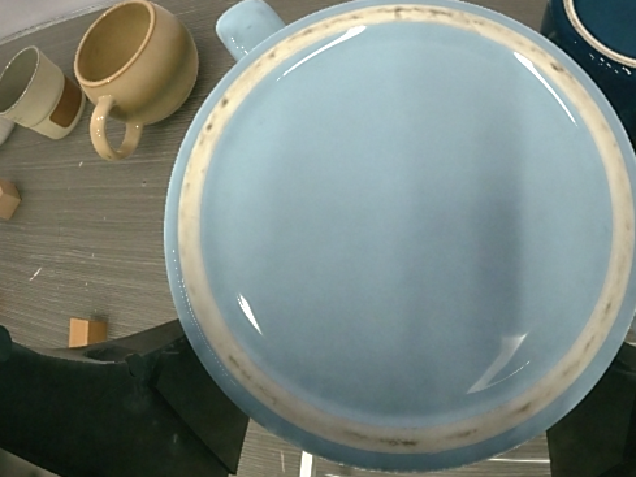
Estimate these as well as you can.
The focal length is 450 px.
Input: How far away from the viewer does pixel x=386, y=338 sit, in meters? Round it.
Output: 0.08 m
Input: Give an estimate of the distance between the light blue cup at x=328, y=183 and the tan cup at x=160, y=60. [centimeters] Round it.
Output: 29 cm
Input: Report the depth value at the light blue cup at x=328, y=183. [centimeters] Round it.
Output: 8 cm
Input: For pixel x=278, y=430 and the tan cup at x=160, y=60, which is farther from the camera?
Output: The tan cup at x=160, y=60
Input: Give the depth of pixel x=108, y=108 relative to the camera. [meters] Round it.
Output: 0.31 m
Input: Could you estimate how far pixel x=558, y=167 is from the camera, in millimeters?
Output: 75 mm
